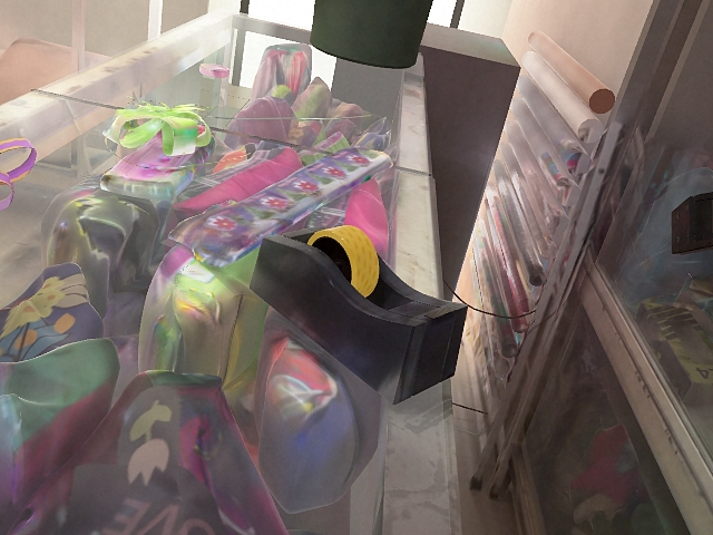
From the look of it, the purple ribbon bow at pixel [8, 178] is 516 mm from the camera.
Of the green ribbon bow at pixel [181, 134] and the spot at [423, 333], the one farther from the camera is the green ribbon bow at pixel [181, 134].
The Euclidean distance from the purple ribbon bow at pixel [8, 178] to the long wrapped gift at pixel [224, 227] measures 166 mm.
The 3D distance between the green ribbon bow at pixel [181, 134] and the black tape dispenser at pixel [402, 362] comes to 313 mm.
Looking through the camera, the spot at [348, 31] is about 1217 mm away.
The vector from the spot at [355, 36] to the spot at [381, 360] has a length of 947 mm.
The camera sees the long wrapped gift at pixel [224, 227] at a depth of 525 mm.
